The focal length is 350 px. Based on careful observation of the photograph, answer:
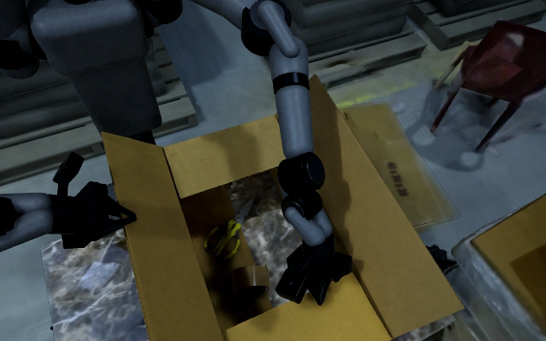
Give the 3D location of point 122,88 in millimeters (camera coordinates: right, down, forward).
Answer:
(-362, -197, 850)

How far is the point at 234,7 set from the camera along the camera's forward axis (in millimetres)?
627

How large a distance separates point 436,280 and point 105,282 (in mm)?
761

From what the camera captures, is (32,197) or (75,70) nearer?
(32,197)

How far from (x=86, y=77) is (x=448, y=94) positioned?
73.80 inches

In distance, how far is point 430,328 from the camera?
912 mm

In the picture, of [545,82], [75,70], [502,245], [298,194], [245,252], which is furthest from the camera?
[545,82]

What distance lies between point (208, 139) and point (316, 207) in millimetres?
345

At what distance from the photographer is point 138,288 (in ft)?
1.81

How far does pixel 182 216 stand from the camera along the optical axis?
2.362 ft

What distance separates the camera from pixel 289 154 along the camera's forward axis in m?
0.59

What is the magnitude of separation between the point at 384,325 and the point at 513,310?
793 millimetres

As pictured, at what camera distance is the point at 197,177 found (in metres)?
0.78

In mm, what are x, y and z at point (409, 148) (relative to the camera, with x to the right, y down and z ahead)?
(828, -132, 2148)

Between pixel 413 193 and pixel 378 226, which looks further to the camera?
pixel 413 193

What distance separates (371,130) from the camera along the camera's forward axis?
219.2cm

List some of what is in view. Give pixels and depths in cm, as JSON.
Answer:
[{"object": "tan packing tape roll", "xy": [254, 274], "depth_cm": 84.4}, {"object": "red chair", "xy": [514, 61], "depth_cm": 171.7}]

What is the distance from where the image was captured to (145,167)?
0.72 meters
